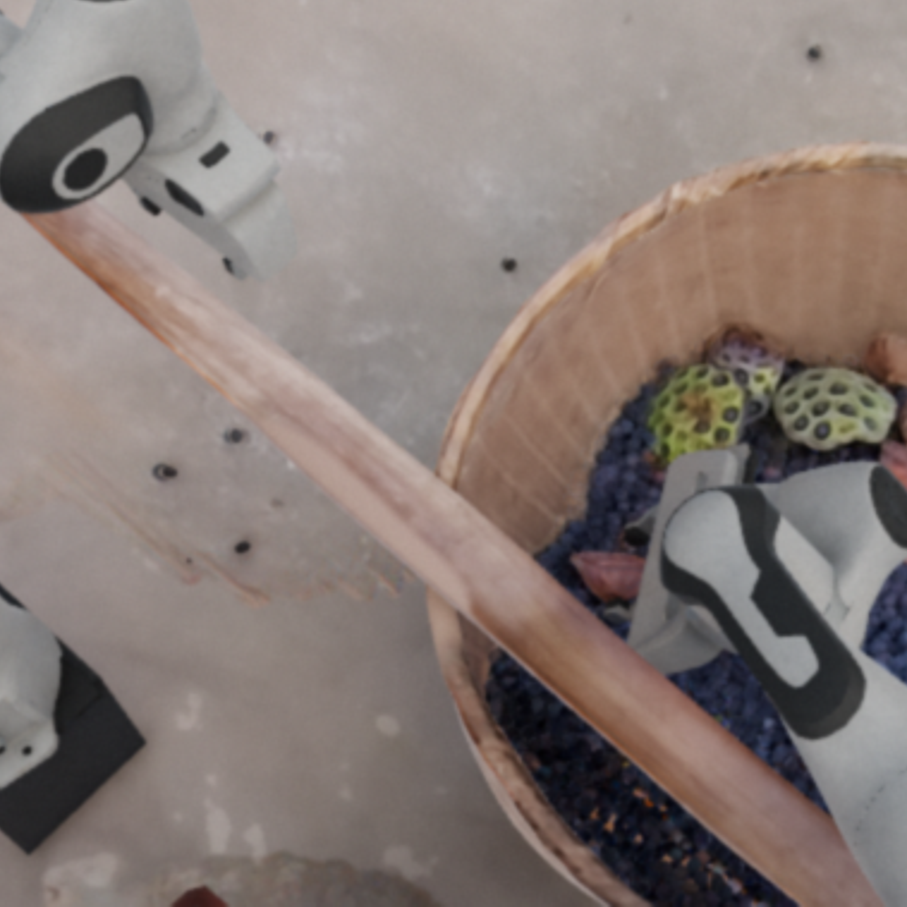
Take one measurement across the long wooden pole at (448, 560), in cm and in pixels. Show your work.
True span: about 6.4 cm
Endpoints: (428, 584), (485, 519)
Span in the image = sqrt((485 - 428)^2 + (584 - 519)^2) = 86 px
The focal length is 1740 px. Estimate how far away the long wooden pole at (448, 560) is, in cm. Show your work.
Distance from the camera = focal length * true span / span in the image = 1740 * 6.4 / 86 = 129.5 cm
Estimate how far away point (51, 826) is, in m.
1.579
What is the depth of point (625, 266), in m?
1.488
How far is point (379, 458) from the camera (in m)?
1.291
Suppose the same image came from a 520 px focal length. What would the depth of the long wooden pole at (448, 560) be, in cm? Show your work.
Distance from the camera = focal length * true span / span in the image = 520 * 6.4 / 86 = 38.7 cm
